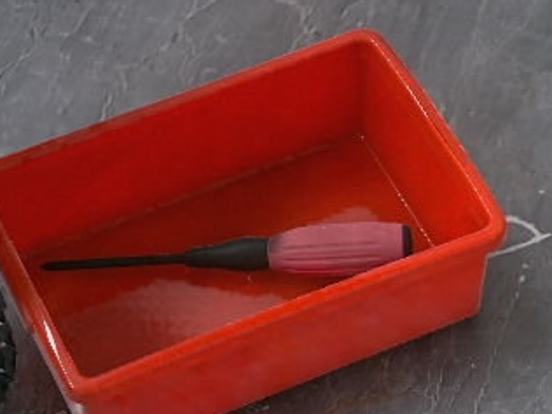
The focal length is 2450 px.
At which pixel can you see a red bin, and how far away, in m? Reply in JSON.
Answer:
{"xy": [208, 346], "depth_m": 0.984}

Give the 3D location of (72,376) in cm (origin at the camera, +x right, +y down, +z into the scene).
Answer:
(-8.1, 6.7, 97.5)

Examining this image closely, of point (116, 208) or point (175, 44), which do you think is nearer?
point (116, 208)

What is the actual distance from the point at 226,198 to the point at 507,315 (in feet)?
0.459

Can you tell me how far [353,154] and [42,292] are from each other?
0.158m

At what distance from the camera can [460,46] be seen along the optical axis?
1172 mm

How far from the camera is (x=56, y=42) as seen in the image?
117.9cm

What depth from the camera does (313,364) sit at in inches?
40.90

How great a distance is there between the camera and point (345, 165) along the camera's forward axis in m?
1.121

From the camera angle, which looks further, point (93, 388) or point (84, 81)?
point (84, 81)

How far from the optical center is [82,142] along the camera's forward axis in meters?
1.060

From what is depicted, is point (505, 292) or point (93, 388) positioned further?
point (505, 292)

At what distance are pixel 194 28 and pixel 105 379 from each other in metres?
0.261

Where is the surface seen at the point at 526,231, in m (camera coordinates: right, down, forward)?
(0.112, 0.011, 1.099)

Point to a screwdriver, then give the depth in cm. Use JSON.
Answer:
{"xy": [289, 250], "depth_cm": 106.8}

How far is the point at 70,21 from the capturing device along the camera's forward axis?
1187 millimetres

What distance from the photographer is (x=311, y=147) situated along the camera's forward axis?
1.126 metres

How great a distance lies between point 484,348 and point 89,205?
0.186 meters

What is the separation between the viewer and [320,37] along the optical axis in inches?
46.35
